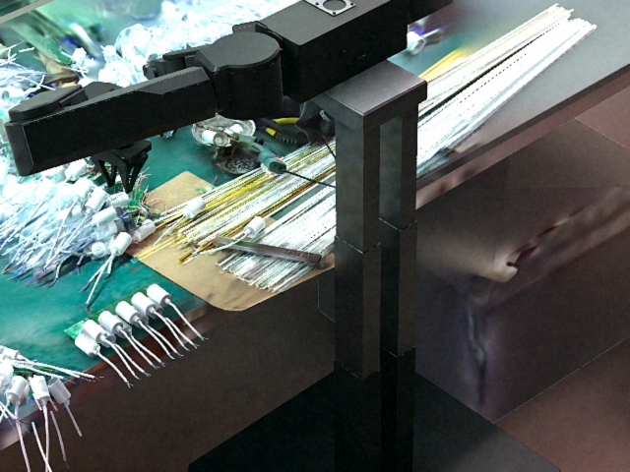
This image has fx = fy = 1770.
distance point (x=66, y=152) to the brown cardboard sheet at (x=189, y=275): 0.6 meters
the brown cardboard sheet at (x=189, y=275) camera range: 3.3 meters
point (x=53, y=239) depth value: 3.4 meters
